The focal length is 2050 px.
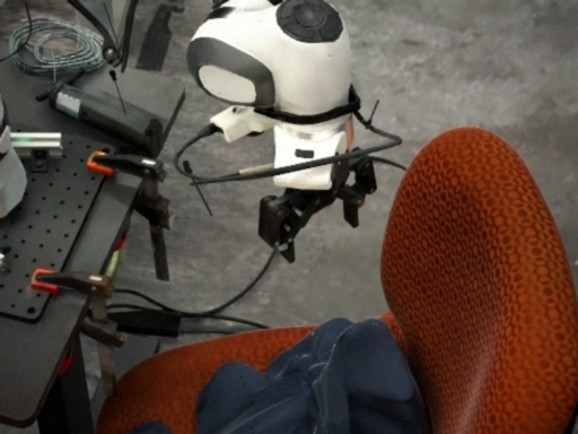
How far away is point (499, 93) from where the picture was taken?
3.869 metres

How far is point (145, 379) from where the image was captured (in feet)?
9.445

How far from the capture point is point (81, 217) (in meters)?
2.713

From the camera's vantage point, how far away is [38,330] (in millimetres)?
2615

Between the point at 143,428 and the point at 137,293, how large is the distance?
23.76 inches

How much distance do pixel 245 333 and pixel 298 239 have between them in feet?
2.481

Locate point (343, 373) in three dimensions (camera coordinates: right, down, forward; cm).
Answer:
(6.9, 19.8, 259.7)

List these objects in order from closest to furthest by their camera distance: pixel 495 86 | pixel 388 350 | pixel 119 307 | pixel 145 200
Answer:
1. pixel 388 350
2. pixel 145 200
3. pixel 119 307
4. pixel 495 86

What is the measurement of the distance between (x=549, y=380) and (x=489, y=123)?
4.992 feet

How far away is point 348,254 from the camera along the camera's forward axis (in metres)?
3.633

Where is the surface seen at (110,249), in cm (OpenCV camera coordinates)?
(-23.6, 4.2, 269.7)

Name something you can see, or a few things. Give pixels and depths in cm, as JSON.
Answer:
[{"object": "coiled cord", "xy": [43, 25], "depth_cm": 293.5}]

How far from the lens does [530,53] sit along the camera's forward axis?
3.932 m

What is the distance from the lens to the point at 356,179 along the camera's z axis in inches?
93.89

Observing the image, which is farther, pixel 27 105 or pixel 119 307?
pixel 119 307

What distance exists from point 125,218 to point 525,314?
2.013 feet

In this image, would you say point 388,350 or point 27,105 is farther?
point 27,105

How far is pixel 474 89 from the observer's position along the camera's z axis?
3.875m
